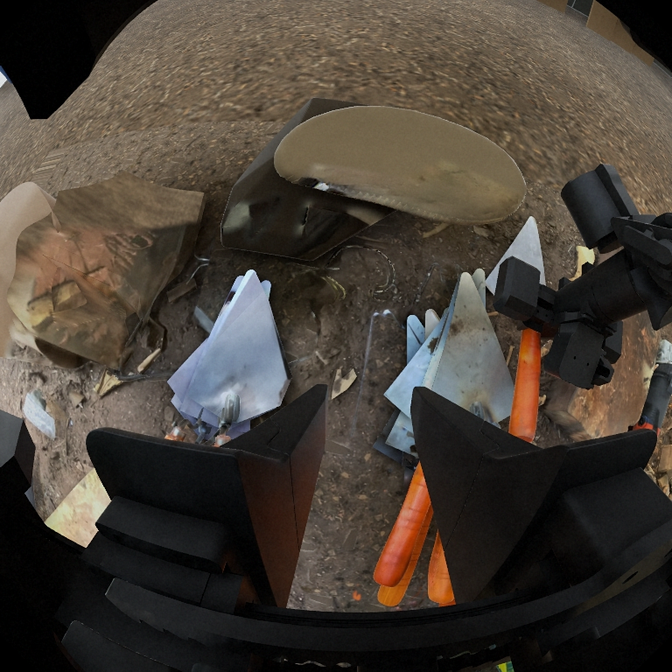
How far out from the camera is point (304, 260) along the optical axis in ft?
1.381

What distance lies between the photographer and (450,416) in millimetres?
77

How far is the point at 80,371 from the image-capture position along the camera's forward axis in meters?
0.403

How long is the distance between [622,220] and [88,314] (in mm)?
600

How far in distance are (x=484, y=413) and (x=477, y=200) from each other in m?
0.254

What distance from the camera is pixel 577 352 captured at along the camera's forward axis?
0.760 ft

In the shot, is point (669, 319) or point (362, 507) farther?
point (362, 507)

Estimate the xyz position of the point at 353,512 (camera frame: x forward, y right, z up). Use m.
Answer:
(0.371, 0.023, -0.237)

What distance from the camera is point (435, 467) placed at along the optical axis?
0.262 feet

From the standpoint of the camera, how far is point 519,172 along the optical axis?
30.8 cm

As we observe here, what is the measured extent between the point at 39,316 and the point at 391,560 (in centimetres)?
50.0

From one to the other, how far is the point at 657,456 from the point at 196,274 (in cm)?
94.8

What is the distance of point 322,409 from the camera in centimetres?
8.9

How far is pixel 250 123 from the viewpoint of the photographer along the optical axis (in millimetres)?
494

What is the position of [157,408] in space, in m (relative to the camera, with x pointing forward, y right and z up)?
(0.399, -0.266, -0.107)

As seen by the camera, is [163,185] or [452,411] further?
[163,185]

